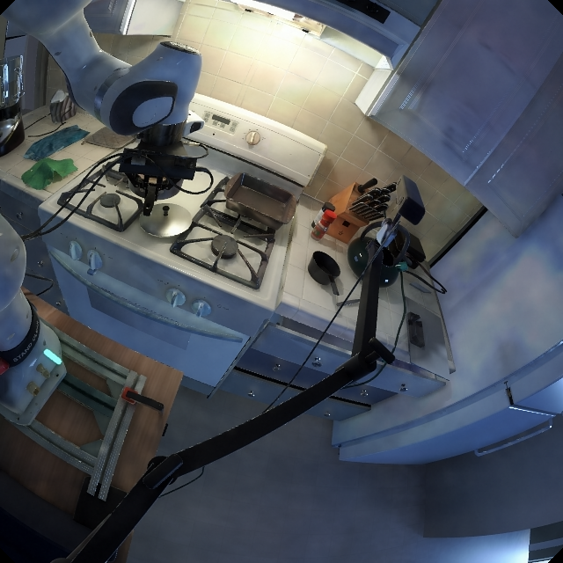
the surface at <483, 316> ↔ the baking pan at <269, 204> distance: 90.4 centimetres
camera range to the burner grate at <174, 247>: 64.1 centimetres
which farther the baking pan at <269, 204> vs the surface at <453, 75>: the baking pan at <269, 204>
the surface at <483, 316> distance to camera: 79.6 centimetres
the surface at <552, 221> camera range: 56.9 centimetres
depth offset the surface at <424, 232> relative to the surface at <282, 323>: 36.5 centimetres
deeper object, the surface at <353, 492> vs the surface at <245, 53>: the surface at <353, 492>
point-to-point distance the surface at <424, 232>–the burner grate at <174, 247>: 109.4 centimetres
